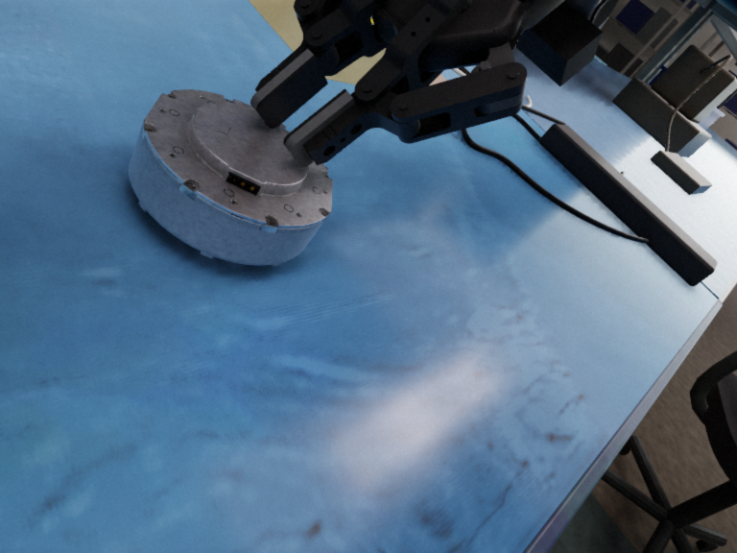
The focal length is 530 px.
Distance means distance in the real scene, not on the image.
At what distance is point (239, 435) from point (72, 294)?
82mm

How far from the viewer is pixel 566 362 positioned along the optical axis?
0.372 metres

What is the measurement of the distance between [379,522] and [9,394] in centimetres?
13.5

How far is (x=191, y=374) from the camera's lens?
20.2 centimetres

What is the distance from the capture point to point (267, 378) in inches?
8.70

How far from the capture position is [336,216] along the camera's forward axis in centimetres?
33.5

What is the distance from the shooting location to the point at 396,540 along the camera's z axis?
0.203 meters

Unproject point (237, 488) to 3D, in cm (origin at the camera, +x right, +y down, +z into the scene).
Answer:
(-4.5, 7.3, 18.3)

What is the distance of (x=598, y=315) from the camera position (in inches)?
18.06

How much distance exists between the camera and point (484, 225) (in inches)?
17.93

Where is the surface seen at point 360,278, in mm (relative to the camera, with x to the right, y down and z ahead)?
(-5, 1, 305)

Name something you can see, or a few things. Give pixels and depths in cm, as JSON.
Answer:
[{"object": "black cable", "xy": [549, 197], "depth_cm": 60.0}, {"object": "motor housing", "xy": [240, 167], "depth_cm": 23.3}, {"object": "power strip", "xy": [656, 228], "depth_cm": 69.1}]

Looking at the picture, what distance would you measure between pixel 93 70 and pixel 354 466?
0.845ft

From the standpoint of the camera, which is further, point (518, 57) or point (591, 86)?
point (591, 86)

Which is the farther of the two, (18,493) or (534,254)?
(534,254)

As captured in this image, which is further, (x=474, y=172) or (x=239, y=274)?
(x=474, y=172)

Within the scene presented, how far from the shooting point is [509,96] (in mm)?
232

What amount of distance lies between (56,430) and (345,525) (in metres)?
0.104
